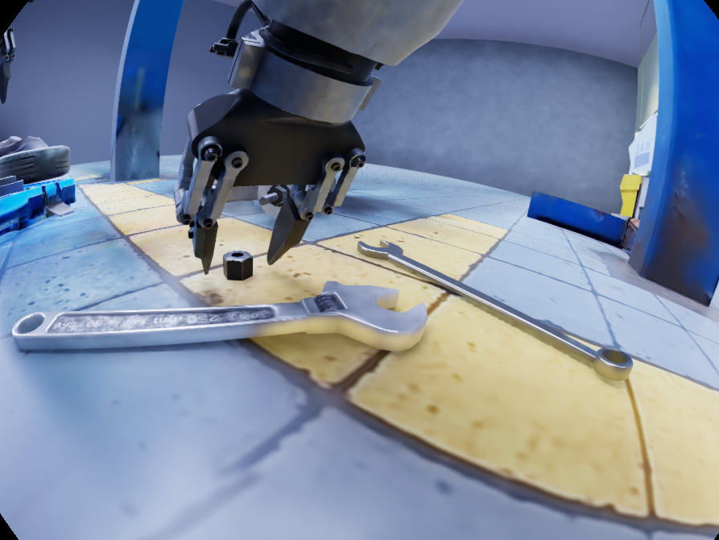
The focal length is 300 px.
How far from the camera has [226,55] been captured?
122 mm

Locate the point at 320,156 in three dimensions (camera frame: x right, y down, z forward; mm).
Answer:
(-20, -58, 146)

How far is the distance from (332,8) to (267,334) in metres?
0.142

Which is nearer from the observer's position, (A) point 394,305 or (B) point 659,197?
(A) point 394,305

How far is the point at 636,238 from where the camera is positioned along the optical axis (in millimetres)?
515

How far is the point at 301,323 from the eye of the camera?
152 mm

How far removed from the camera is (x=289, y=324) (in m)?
0.149

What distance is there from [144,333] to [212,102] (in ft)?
0.363

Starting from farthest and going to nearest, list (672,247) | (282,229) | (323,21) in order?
(672,247) > (282,229) > (323,21)

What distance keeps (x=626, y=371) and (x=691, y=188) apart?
0.600m

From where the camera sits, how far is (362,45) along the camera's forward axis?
8.0 cm

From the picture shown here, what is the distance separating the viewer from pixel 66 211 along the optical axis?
1.082 ft

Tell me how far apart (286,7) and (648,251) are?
2.380 ft

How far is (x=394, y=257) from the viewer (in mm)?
281

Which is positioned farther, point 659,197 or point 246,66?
point 659,197

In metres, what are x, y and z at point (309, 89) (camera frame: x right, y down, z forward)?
(-0.018, -0.065, 0.095)

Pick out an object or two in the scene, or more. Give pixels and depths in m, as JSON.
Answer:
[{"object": "blue plastic tool case", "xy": [64, 191], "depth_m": 0.342}, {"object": "dark hex nut", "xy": [236, 267], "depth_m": 0.204}, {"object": "blue steel post", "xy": [664, 244], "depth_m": 0.391}, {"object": "silver adjustable wrench", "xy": [351, 305], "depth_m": 0.166}, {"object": "silver open end wrench", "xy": [617, 361], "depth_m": 0.141}]

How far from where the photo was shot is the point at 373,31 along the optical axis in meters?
0.074
